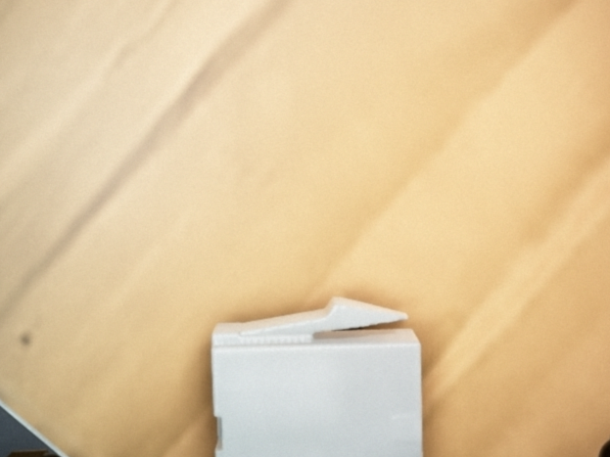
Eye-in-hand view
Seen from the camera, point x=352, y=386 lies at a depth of 12.8 centimetres.
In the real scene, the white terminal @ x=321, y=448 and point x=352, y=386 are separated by 0.9 centimetres, point to point.
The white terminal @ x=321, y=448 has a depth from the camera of 12.9 centimetres.
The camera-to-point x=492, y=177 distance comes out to 13.6 centimetres.
